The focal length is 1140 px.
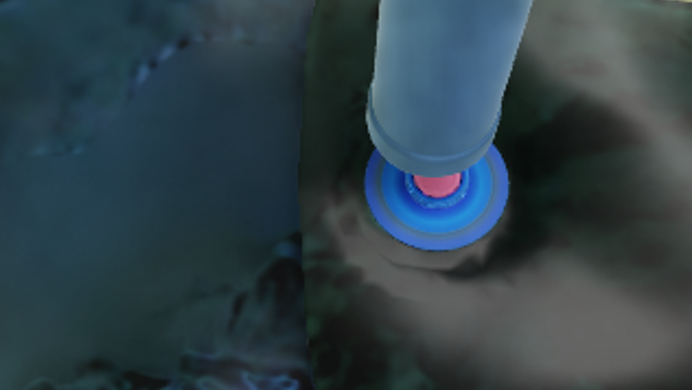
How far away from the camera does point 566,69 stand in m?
0.423

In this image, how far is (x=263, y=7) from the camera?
1.440 ft

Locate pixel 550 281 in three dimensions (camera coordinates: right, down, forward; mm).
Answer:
(71, 30, 393)

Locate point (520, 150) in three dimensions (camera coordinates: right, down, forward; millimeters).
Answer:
(64, -16, 417)

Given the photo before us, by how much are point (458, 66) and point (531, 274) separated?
0.115 metres

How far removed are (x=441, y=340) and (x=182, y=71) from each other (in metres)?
0.140

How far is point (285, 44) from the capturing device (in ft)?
1.422

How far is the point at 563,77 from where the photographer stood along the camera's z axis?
0.422 meters

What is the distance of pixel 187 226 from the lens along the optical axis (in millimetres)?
408

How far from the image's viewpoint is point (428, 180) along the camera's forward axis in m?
0.407

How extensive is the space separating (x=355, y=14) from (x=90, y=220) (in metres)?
0.126

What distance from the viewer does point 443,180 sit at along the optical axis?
407mm

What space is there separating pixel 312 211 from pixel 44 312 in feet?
0.328

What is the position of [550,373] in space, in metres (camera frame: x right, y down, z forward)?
(0.068, 0.059, 0.375)

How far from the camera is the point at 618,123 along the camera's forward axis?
0.413 metres

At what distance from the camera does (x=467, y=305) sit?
0.392 meters
